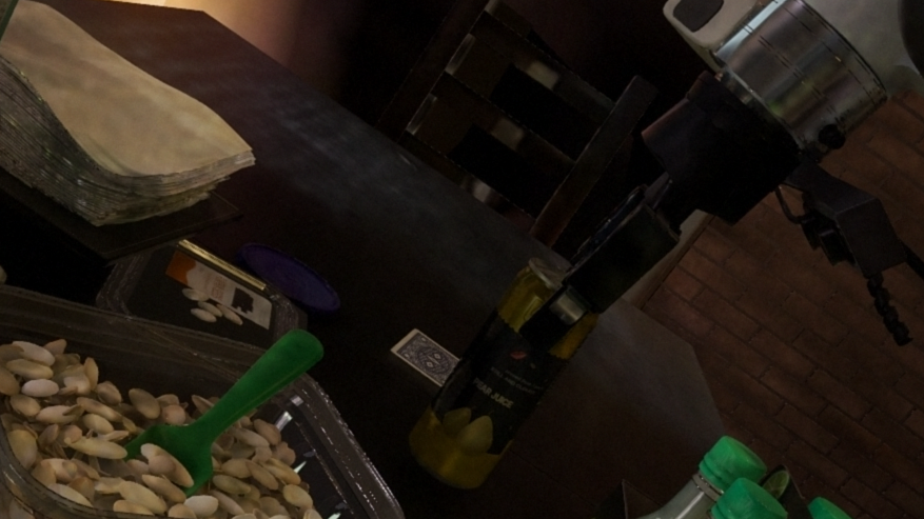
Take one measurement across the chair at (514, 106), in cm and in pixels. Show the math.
Actual span ~ 40.2 cm
Endpoints: (426, 46), (605, 168)
Span in pixels = sqrt((605 - 426)**2 + (168 - 46)**2) = 217 px
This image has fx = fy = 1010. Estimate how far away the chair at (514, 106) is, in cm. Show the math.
Distance from the camera = focal length * actual span / span in pixels = 1010 * 40.2 / 217 = 187.1 cm
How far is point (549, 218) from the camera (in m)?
1.909
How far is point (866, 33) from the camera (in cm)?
49.8
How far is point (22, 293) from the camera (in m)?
0.407
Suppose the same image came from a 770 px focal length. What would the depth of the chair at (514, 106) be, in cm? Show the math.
Distance from the camera = focal length * actual span / span in pixels = 770 * 40.2 / 217 = 142.6 cm
